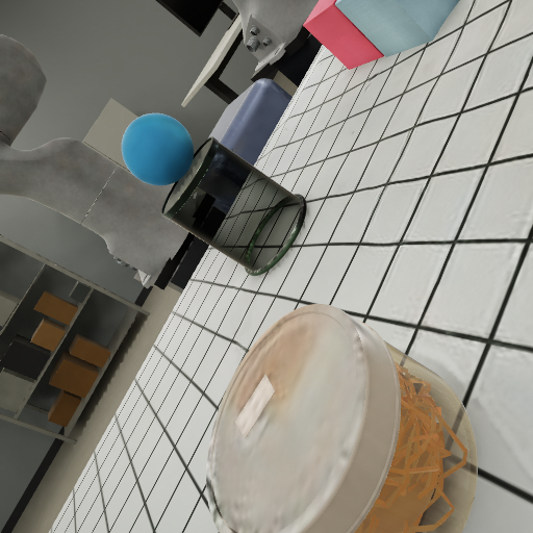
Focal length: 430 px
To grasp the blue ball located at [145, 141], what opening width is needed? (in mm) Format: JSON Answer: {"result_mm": 60}
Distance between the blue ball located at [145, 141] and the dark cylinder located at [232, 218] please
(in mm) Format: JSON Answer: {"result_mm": 96}
